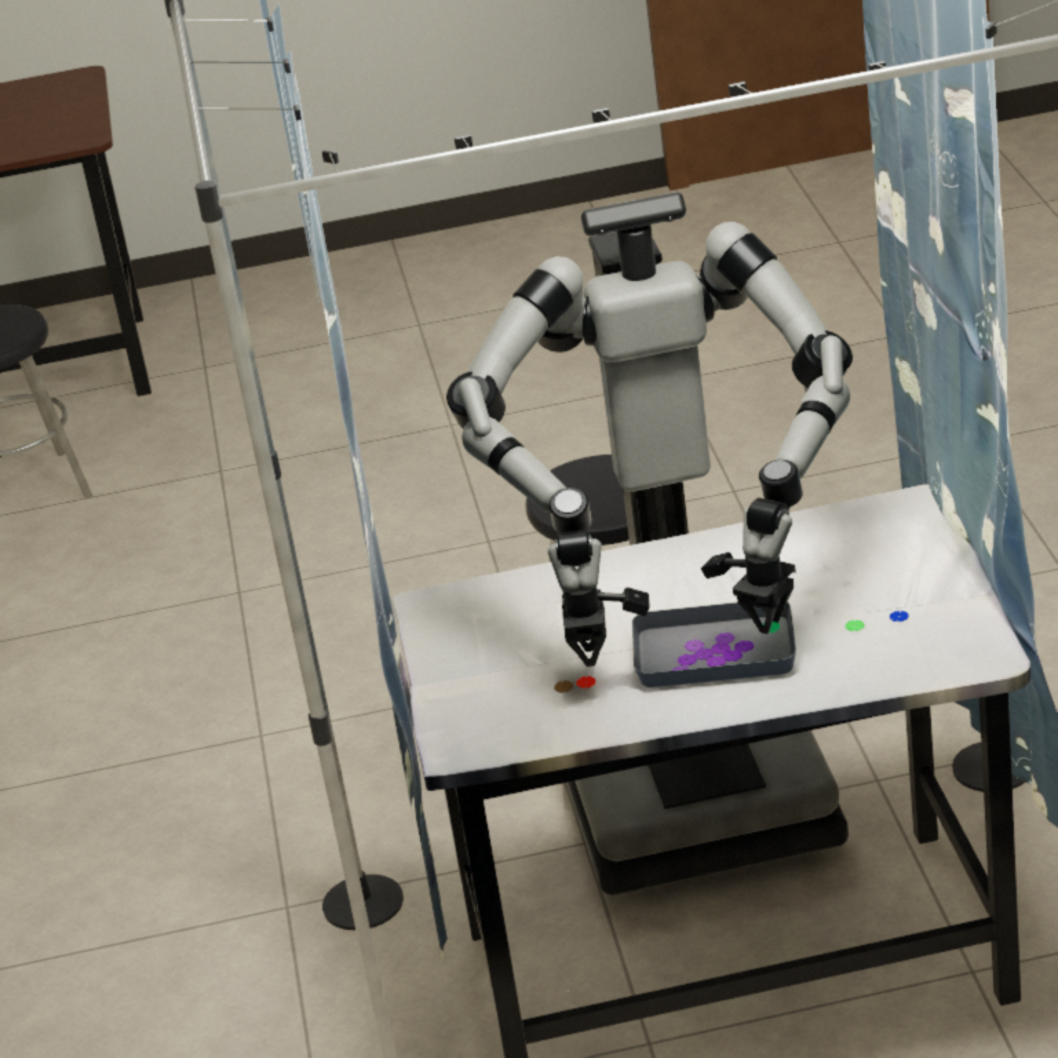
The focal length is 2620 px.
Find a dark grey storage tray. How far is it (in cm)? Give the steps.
Position in the image: (772, 650)
Edge pixels: (633, 650), (794, 634)
Apparent span = √((794 - 633)² + (650 - 634)²) = 162 px
Physical span ≈ 27.0 cm
Distance = focal length × physical span / apparent span = 2620 × 27.0 / 162 = 436.7 cm
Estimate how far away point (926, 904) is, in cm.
489.7
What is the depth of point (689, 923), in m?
4.939
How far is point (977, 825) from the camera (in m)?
5.074
